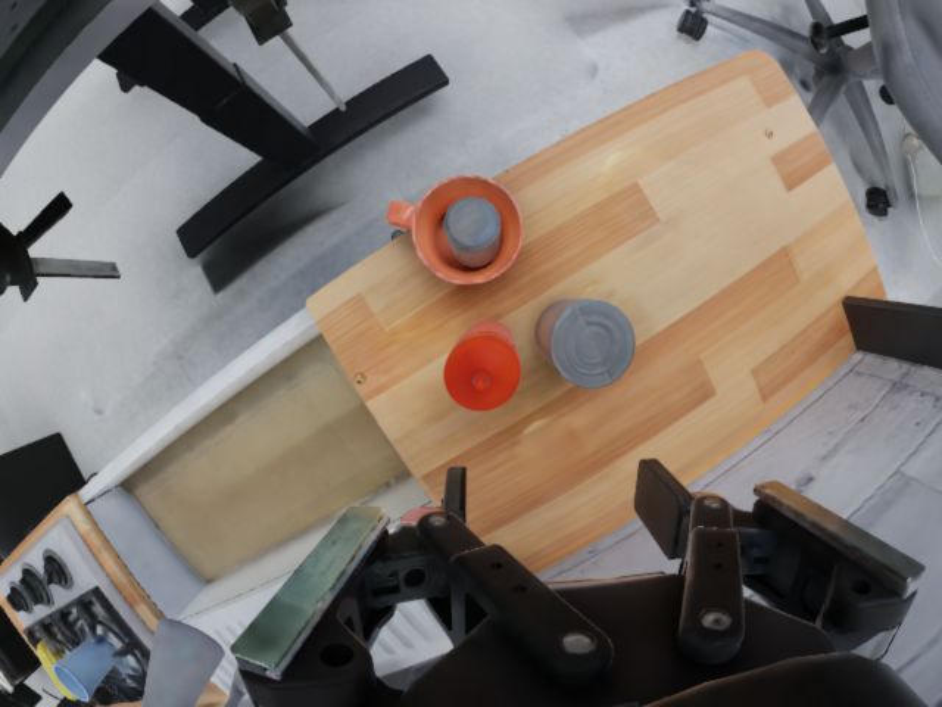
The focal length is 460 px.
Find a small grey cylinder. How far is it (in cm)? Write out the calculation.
Pixel: (467, 234)
Edges: (444, 231), (500, 231)
Size in pixels = 500 - 444 = 56 px
Real size ~ 2.7 cm
Depth = focal length * real size / size in pixels = 460 * 2.7 / 56 = 22.2 cm
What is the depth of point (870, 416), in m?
0.21
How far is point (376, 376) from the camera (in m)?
0.28
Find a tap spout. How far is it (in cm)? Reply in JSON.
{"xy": [183, 665], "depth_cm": 15.0}
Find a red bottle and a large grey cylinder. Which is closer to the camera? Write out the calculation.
Red bottle: at (495, 373), depth ~ 18.5 cm
Large grey cylinder: at (577, 343), depth ~ 21.7 cm
Compare the depths: 18.5 < 21.7
Closer: red bottle
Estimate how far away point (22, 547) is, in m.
0.32
